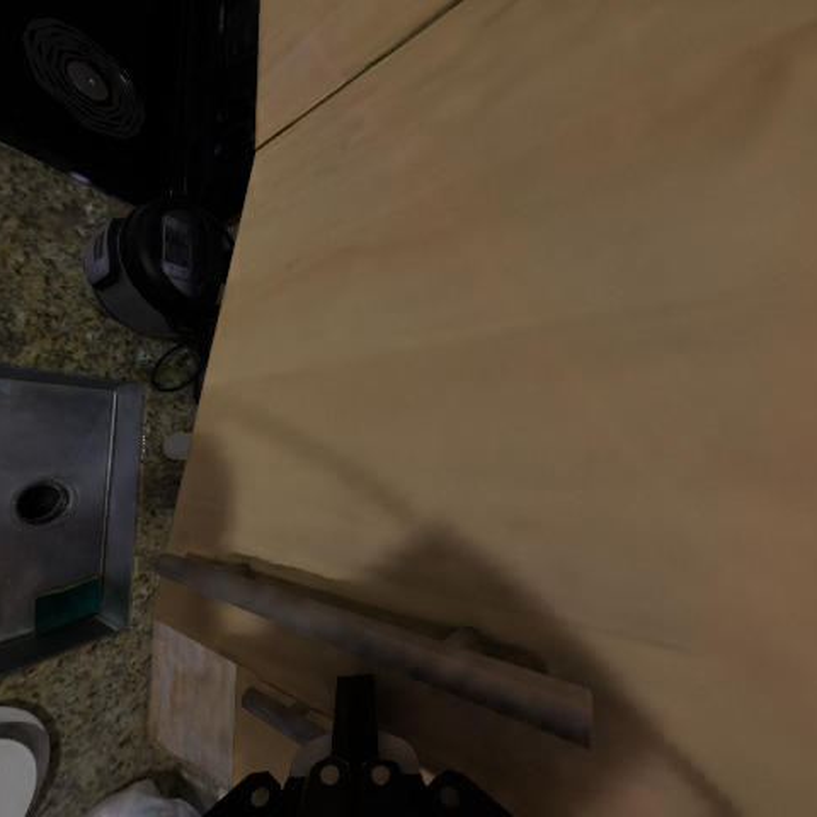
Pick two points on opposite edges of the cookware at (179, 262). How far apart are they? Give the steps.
Physical span ≈ 18.5 cm
Opposite edges: (148, 294), (219, 223)
Span in the image = sqrt((219 - 148)^2 + (294 - 223)^2) = 100 px
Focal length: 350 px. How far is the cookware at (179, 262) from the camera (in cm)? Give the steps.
Depth = focal length * physical span / span in the image = 350 * 18.5 / 100 = 64.8 cm
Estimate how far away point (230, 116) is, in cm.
71.1
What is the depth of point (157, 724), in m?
0.728
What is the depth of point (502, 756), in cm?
11.1
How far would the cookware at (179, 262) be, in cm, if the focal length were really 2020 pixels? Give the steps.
Depth = focal length * physical span / span in the image = 2020 * 18.5 / 100 = 373.7 cm
